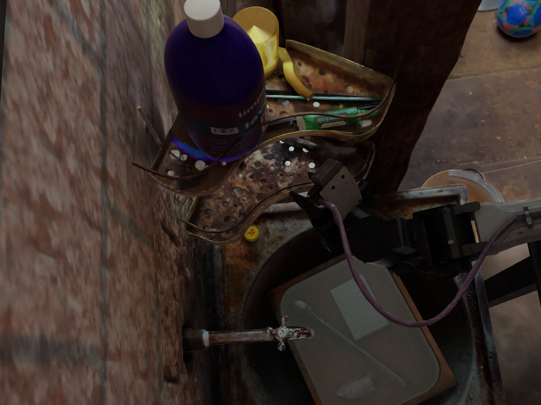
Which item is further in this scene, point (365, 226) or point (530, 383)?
point (530, 383)

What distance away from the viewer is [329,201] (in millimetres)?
764

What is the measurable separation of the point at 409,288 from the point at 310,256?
225 mm

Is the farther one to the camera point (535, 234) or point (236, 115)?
point (535, 234)

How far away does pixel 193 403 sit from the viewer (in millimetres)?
898

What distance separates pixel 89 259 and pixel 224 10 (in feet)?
5.601

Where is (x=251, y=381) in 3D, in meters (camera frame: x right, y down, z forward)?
(-0.036, 0.342, 1.102)

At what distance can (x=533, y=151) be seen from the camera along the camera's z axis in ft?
7.129

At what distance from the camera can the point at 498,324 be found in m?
1.867

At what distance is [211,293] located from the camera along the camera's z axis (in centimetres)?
111.1

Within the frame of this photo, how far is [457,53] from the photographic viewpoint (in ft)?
2.434

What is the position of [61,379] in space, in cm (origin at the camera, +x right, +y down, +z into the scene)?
(-15.7, 13.3, 43.3)

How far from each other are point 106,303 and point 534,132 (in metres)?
2.053

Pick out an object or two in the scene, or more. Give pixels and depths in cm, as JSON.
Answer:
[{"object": "yellow curved handle", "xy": [287, 68], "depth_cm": 78.7}]

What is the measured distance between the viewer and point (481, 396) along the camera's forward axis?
41.35 inches

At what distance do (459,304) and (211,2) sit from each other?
2.654 feet

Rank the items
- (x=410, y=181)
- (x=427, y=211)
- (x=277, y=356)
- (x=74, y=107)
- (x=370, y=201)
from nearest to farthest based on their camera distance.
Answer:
(x=74, y=107), (x=427, y=211), (x=370, y=201), (x=277, y=356), (x=410, y=181)

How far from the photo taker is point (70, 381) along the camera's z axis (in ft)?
1.474
